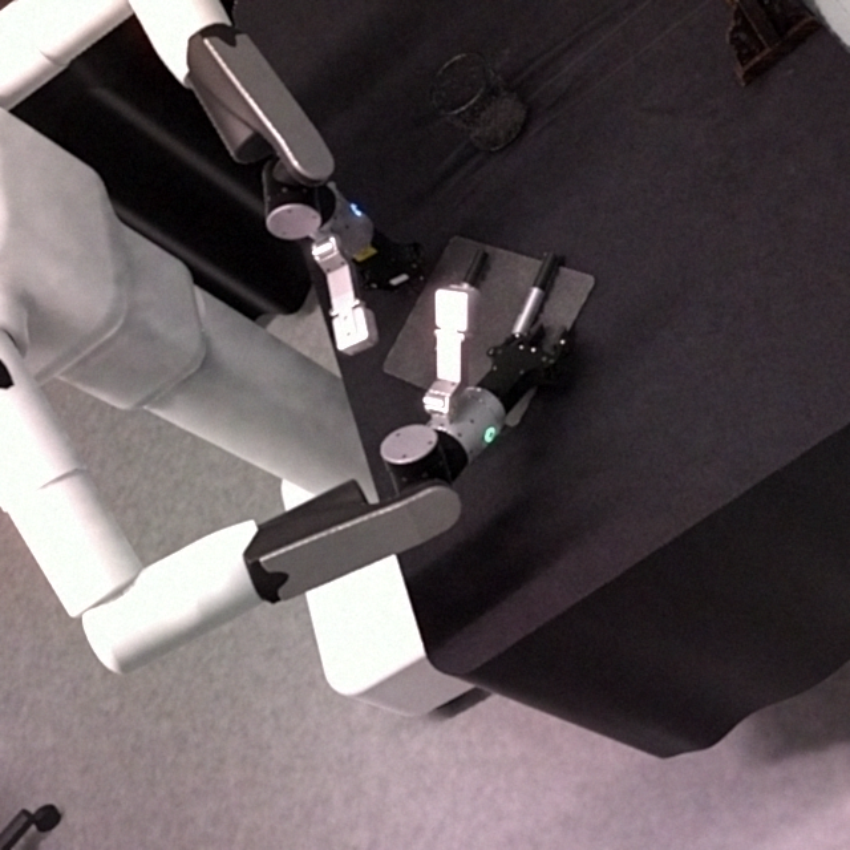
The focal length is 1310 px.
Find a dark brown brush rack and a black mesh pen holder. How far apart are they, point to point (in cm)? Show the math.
Dark brown brush rack: pixel (763, 35), depth ~ 142.3 cm
Black mesh pen holder: pixel (493, 117), depth ~ 160.9 cm
Offset in the image plane ~ 28.7 cm
Depth offset = 160.9 - 142.3 = 18.6 cm
Distance = sqrt(offset in the image plane**2 + depth offset**2) = sqrt(28.7**2 + 18.6**2) = 34.2 cm
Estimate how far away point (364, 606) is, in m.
2.137
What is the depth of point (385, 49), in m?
1.873
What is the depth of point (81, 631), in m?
2.935
